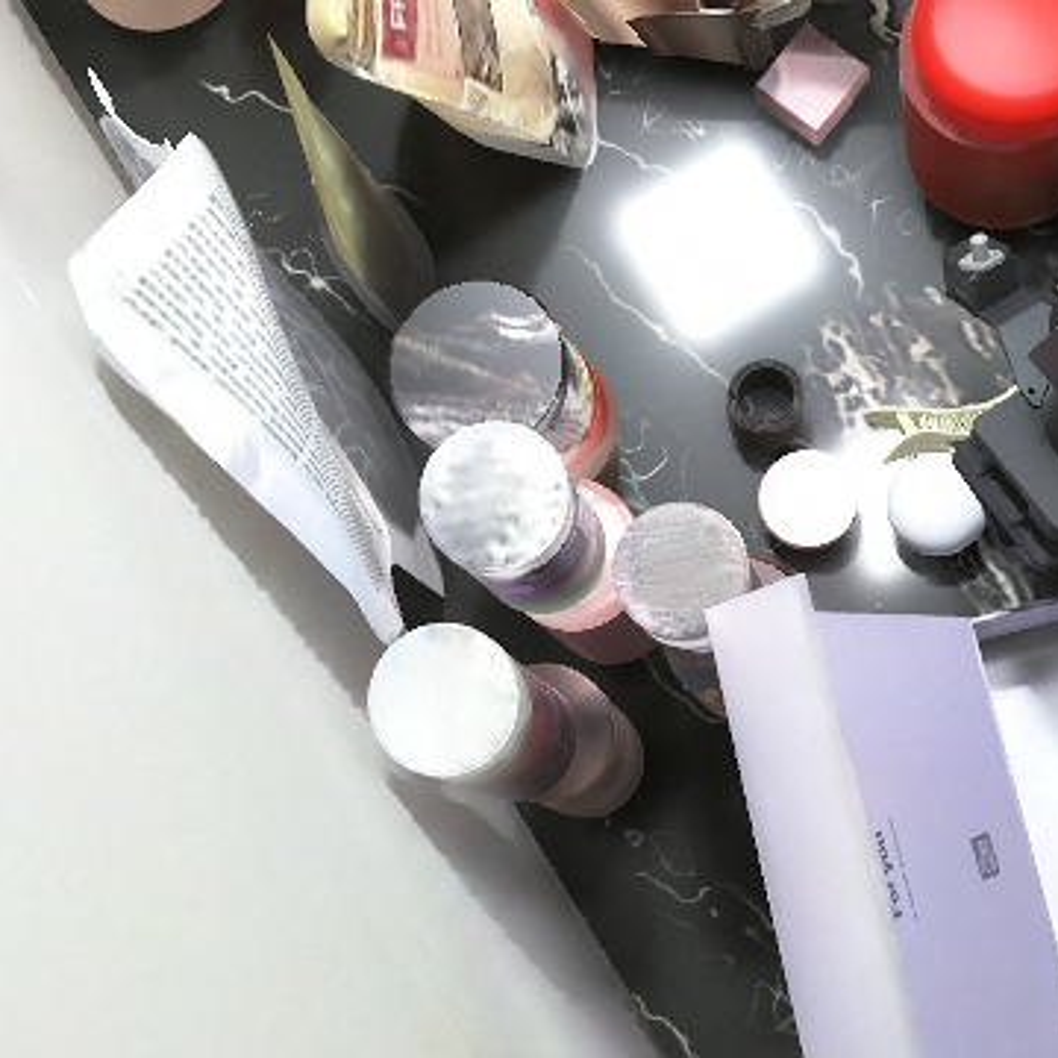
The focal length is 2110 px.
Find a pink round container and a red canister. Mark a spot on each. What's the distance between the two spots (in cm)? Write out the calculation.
Pink round container: pixel (794, 506), depth ~ 108.6 cm
Red canister: pixel (991, 186), depth ~ 105.3 cm
Offset in the image plane ~ 18.4 cm
Depth offset = 108.6 - 105.3 = 3.3 cm
Straight-line distance = sqrt(offset in the image plane**2 + depth offset**2) = sqrt(18.4**2 + 3.3**2) = 18.7 cm
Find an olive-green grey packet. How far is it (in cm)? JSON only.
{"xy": [380, 274], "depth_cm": 106.9}
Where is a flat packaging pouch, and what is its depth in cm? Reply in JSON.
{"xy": [166, 254], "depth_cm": 80.8}
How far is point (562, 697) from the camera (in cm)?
95.0
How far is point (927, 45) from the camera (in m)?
0.991
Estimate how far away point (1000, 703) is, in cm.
107.1
